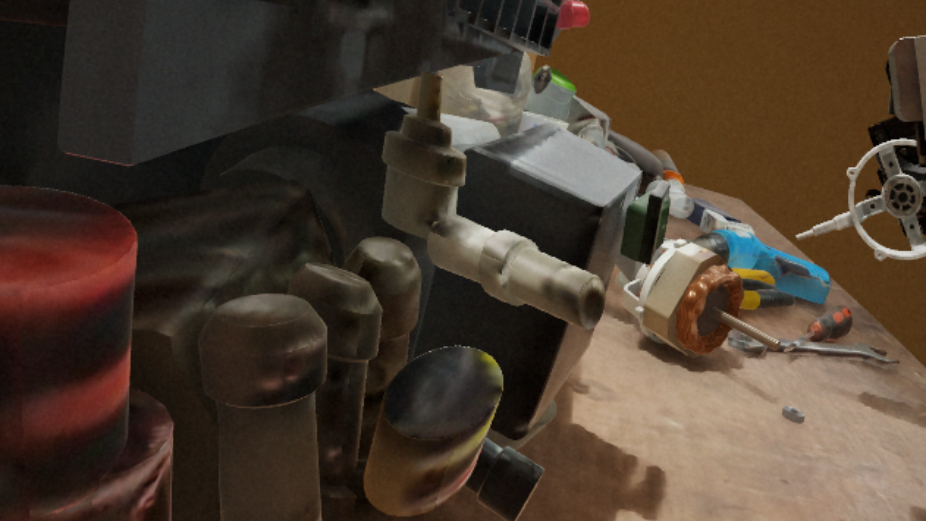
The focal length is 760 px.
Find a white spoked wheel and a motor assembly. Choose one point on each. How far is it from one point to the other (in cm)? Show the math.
White spoked wheel: pixel (897, 200), depth: about 48.1 cm
Motor assembly: pixel (688, 300), depth: about 51.9 cm
Difference in the image plane: about 17.8 cm
Depth difference = 51.9 - 48.1 = 3.8 cm
Total distance = sqrt(difference in the image plane^2 + depth difference^2) = sqrt(17.8^2 + 3.8^2) = 18.2 cm
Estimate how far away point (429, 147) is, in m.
0.248
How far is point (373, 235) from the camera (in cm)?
28.3
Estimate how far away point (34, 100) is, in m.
0.241
